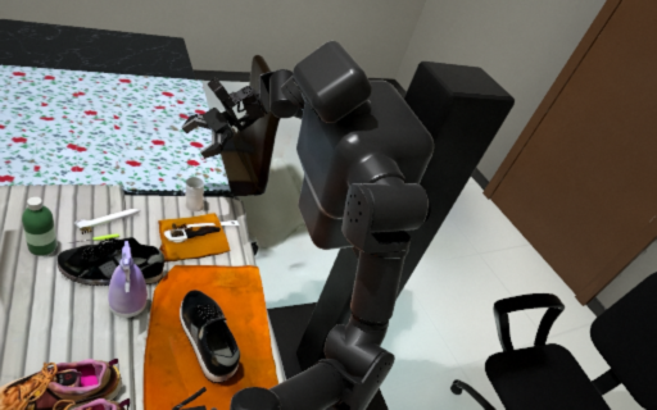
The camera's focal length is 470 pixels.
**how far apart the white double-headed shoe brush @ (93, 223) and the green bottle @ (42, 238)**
6 inches.

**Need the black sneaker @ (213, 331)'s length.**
9 inches.

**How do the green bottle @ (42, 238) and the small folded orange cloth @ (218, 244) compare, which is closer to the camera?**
The green bottle.

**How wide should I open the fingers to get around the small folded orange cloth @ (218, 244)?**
7 inches.

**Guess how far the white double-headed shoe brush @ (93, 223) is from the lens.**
50 inches.

